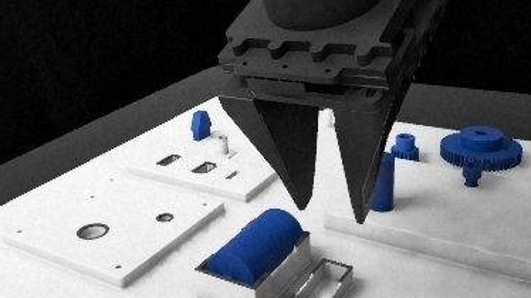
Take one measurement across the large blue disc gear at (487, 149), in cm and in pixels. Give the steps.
Physical size ≈ 6.2 cm
Endpoints: (440, 149), (522, 149)
Apparent size = 522 − 440 = 82 px
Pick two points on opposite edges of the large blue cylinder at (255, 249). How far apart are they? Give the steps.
Physical size ≈ 2.9 cm
Endpoints: (240, 231), (273, 271)
Apparent size = √((273 − 240)² + (271 − 231)²) = 52 px
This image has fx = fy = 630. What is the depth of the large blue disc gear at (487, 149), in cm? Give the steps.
Distance = focal length × physical size / apparent size = 630 × 6.2 / 82 = 47.6 cm
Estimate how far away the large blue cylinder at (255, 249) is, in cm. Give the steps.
Distance = focal length × physical size / apparent size = 630 × 2.9 / 52 = 35.1 cm
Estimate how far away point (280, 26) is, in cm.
27.9
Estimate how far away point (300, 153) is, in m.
0.321
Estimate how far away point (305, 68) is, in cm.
26.0
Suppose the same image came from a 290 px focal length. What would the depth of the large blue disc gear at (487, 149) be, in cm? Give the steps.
Distance = focal length × physical size / apparent size = 290 × 6.2 / 82 = 21.9 cm
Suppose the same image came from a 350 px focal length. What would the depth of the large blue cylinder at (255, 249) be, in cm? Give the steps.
Distance = focal length × physical size / apparent size = 350 × 2.9 / 52 = 19.5 cm
